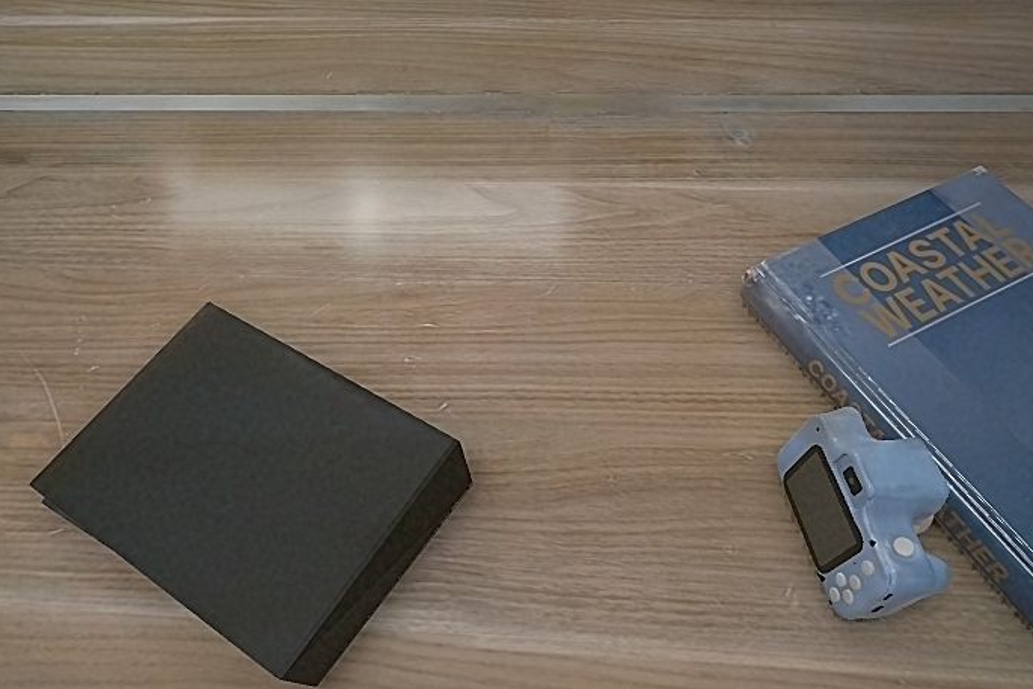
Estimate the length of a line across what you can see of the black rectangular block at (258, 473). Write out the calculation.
Actual span ≈ 12.5 cm
Endpoints: (169, 594), (334, 372)
Apparent span = √((334 - 169)² + (594 - 372)²) = 277 px
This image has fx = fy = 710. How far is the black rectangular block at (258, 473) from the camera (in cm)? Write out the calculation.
Distance = focal length × actual span / apparent span = 710 × 12.5 / 277 = 32.0 cm
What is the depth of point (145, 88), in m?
0.513
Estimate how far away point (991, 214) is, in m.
0.397
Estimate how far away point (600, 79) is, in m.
0.501
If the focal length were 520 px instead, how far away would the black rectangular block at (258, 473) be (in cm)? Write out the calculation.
Distance = focal length × actual span / apparent span = 520 × 12.5 / 277 = 23.5 cm
